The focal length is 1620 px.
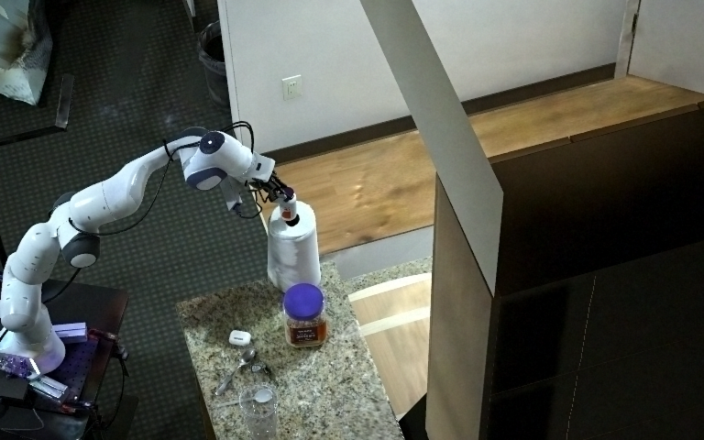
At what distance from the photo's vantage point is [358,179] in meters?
6.256

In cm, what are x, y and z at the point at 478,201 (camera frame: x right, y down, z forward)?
(22.5, -3.4, 288.9)

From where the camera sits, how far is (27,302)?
14.828 feet

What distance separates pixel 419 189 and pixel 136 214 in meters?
1.088

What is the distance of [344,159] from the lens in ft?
20.723

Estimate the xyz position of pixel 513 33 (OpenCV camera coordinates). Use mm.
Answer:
(612, -706, 6123)

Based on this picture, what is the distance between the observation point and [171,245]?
608.4 cm

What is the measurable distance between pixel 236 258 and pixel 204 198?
310mm

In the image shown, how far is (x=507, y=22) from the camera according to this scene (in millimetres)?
6061

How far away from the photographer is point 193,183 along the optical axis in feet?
14.003

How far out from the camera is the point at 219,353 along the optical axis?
4663mm

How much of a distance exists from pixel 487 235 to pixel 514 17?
3280 mm

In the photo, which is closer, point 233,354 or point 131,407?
point 233,354

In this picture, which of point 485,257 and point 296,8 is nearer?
point 485,257

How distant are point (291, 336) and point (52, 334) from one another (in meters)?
0.721

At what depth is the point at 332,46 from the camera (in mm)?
5862

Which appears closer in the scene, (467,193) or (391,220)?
(467,193)
